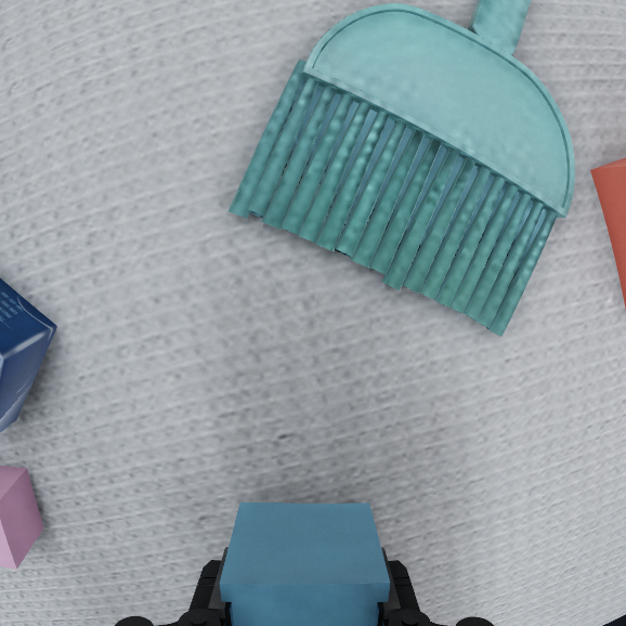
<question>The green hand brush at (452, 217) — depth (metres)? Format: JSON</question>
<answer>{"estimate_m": 0.180}</answer>
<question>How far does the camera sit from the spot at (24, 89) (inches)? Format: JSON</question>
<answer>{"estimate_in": 6.4}</answer>
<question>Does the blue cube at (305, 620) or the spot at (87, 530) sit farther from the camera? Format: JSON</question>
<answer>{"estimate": "spot at (87, 530)"}</answer>
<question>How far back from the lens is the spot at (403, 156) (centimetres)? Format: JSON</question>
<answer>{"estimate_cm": 17.4}</answer>
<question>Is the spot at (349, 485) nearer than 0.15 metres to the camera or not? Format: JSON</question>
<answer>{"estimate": false}</answer>
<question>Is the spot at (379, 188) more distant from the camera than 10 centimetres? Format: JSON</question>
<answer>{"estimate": true}</answer>
